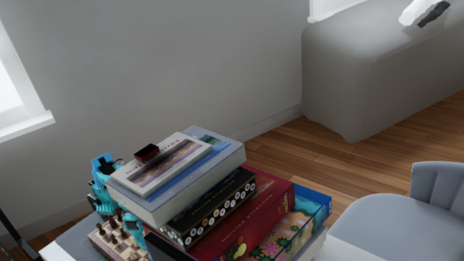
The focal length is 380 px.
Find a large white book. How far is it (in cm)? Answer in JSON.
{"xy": [318, 239], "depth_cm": 83.2}
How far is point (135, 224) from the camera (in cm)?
87.8
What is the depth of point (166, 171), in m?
0.72
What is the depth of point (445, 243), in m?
1.25
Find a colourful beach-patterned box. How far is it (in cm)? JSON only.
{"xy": [304, 227], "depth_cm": 78.5}
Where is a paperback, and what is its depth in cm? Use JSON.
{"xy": [151, 173], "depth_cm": 72.2}
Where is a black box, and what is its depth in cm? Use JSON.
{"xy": [239, 188], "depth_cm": 74.1}
